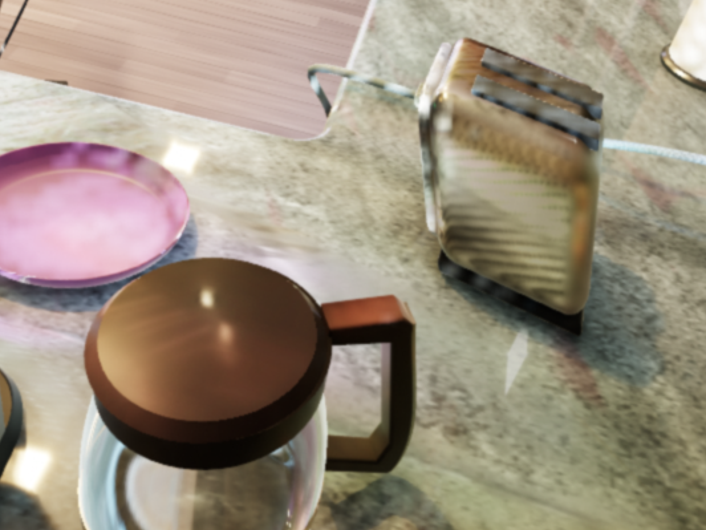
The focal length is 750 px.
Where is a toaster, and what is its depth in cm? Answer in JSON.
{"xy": [489, 223], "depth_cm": 65.0}
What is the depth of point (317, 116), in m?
2.452
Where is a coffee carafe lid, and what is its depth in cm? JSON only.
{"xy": [167, 375], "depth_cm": 37.6}
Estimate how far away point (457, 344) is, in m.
0.667
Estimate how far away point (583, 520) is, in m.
0.569
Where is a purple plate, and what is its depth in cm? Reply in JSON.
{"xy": [21, 214], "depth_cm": 68.9}
